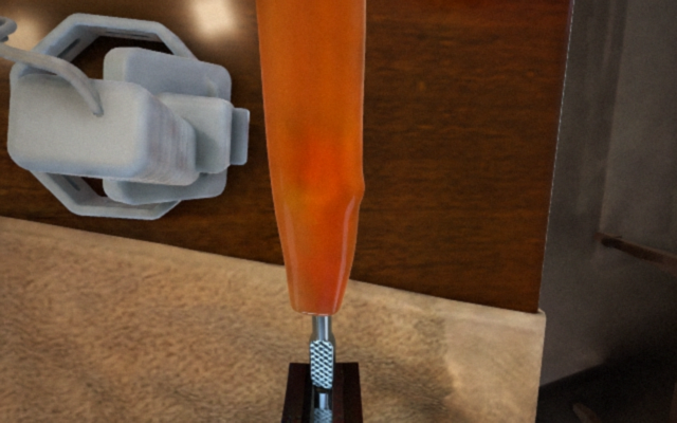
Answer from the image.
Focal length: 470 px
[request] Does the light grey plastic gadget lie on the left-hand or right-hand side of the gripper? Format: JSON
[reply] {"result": "left"}
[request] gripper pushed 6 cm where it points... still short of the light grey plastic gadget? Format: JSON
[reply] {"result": false}
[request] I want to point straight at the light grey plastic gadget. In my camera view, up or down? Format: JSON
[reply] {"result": "up"}
